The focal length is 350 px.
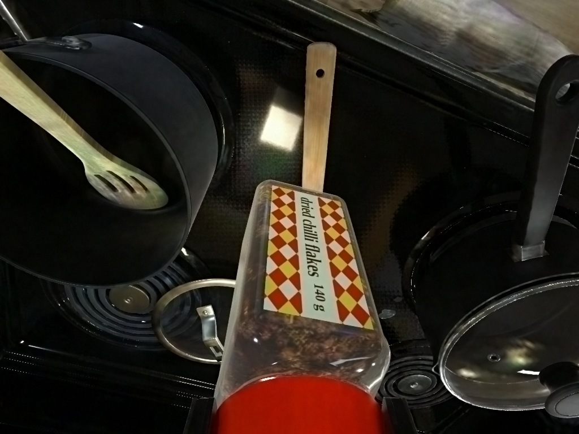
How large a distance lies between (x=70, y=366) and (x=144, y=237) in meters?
0.361

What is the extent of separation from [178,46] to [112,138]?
0.349 ft

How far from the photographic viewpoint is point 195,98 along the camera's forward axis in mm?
282

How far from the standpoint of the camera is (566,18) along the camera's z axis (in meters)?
1.063

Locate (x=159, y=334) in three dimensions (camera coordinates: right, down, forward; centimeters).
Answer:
(-17.7, 16.0, 47.3)

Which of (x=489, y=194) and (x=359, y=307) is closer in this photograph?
(x=359, y=307)

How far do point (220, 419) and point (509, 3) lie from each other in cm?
135.4

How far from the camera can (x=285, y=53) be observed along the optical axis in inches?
11.93

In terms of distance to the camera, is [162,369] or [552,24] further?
[552,24]

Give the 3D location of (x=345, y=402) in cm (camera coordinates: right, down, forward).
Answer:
(1.6, 5.3, 10.0)

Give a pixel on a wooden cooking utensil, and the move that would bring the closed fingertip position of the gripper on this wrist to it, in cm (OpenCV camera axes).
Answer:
[317, 150], offset (2.4, -13.0, 21.3)

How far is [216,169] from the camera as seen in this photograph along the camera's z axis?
0.360m

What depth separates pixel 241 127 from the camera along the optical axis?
341 mm

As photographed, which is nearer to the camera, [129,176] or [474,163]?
[129,176]

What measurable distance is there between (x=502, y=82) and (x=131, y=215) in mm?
531

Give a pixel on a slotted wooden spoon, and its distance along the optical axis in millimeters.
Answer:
[106,161], 278 millimeters

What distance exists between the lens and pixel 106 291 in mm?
516

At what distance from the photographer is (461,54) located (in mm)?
387

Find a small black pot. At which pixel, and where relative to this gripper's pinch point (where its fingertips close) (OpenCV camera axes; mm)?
[457, 272], offset (168, -9, 236)

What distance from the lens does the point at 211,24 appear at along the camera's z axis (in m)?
0.291
